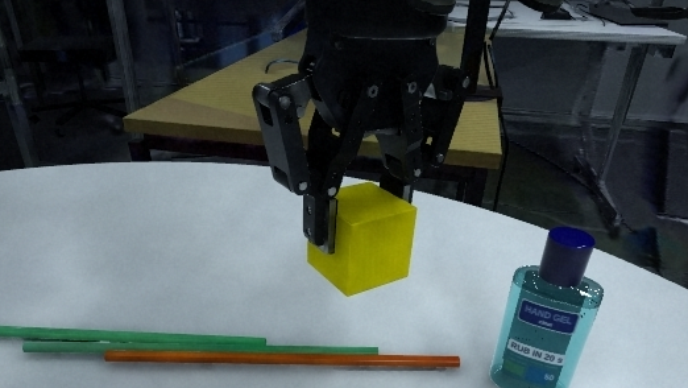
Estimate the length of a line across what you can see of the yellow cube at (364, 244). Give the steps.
Actual span: about 6.8 cm
Edge pixels: (337, 288), (396, 196)
Span in the image = sqrt((396 - 337)^2 + (288 - 196)^2) = 109 px
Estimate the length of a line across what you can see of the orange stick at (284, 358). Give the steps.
Actual span: about 24.5 cm
Edge pixels: (104, 355), (459, 362)
Span in the image = sqrt((459 - 104)^2 + (362 - 355)^2) = 355 px
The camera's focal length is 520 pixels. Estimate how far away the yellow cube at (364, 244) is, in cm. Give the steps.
Depth = focal length * actual span / span in the image = 520 * 6.8 / 109 = 32.4 cm
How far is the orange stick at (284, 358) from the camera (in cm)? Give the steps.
Depth = focal length * actual span / span in the image = 520 * 24.5 / 355 = 35.9 cm
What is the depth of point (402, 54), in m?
0.279
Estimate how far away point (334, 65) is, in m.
0.259
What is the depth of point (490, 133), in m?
0.795
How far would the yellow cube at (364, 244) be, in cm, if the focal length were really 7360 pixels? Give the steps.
Depth = focal length * actual span / span in the image = 7360 * 6.8 / 109 = 459.2 cm
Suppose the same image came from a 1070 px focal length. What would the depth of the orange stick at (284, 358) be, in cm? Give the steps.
Depth = focal length * actual span / span in the image = 1070 * 24.5 / 355 = 73.8 cm
